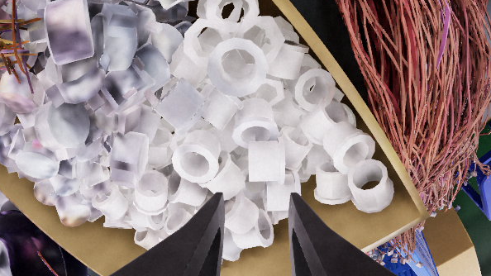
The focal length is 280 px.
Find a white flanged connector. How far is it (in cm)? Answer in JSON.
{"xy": [273, 156], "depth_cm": 13.0}
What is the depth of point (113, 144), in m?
0.123
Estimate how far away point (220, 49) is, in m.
0.102
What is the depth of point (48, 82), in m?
0.087
